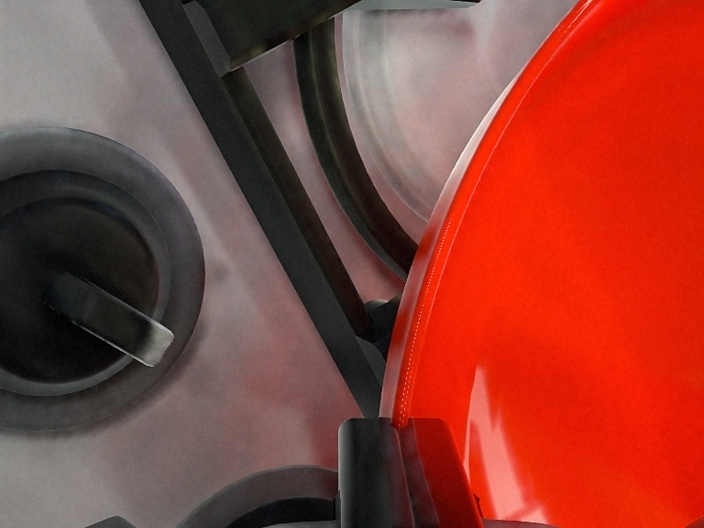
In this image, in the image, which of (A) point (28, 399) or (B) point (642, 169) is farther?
(B) point (642, 169)

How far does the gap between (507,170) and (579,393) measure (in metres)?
0.045

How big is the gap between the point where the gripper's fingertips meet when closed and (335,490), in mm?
48

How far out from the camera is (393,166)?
15.4 centimetres

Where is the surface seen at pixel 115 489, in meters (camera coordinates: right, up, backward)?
(-0.041, -0.040, -0.136)

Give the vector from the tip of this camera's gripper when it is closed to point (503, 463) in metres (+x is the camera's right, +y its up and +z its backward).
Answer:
(0.021, -0.005, -0.028)

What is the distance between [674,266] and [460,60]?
58 mm

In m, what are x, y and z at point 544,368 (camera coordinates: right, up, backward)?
(0.035, -0.019, -0.140)

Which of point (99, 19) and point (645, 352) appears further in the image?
point (645, 352)

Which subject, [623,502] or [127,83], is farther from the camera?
[623,502]

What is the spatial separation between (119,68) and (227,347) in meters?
0.052

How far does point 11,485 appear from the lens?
128 mm

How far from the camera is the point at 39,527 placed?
131 millimetres

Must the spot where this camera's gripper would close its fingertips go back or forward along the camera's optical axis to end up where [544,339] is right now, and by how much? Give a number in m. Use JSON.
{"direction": "forward", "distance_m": 0.029}

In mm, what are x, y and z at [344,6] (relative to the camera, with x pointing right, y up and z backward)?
(-1, 41, -124)

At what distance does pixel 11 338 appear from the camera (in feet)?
0.363

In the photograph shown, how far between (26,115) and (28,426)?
0.050m

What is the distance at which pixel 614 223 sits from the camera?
14.4 centimetres

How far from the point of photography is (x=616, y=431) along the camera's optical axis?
0.491 feet

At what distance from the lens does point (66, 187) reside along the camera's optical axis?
0.381ft

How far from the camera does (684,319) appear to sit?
0.510 feet

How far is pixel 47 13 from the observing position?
0.121 m

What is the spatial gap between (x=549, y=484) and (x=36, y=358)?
92 mm

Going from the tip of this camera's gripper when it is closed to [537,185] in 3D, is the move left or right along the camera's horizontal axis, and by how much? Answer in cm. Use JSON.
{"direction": "right", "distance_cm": 2.6}

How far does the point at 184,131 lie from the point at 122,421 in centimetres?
5.2
